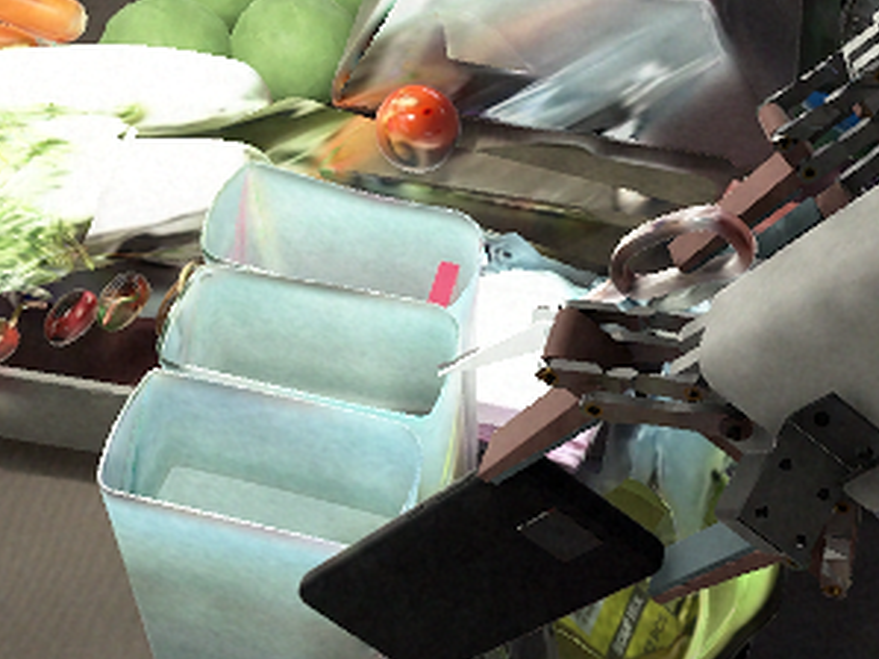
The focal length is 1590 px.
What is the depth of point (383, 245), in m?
0.957
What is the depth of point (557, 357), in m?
0.498
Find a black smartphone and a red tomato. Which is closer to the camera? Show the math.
Black smartphone: at (501, 542), depth: about 59.5 cm
Red tomato: at (421, 113), depth: about 110.9 cm
Comparison: 59.5 < 110.9
Closer to the camera: black smartphone
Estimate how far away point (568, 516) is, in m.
0.571
